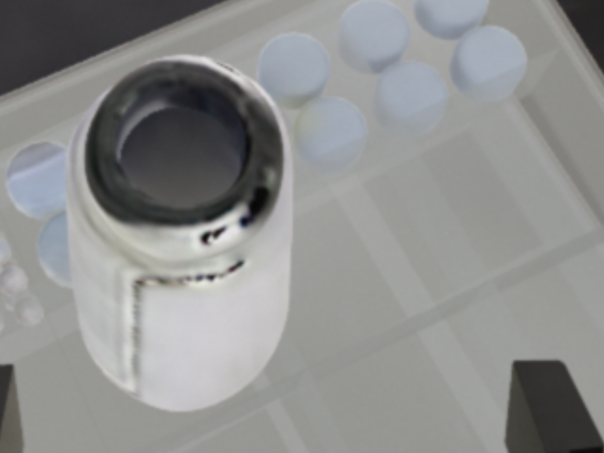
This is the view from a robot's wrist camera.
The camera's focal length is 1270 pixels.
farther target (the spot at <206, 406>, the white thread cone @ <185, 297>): the spot at <206, 406>
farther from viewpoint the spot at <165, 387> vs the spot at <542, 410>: the spot at <165, 387>
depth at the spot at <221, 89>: 221 millimetres
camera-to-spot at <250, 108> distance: 220 millimetres
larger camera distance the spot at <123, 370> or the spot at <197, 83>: the spot at <123, 370>
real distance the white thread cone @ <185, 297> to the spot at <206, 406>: 79 millimetres
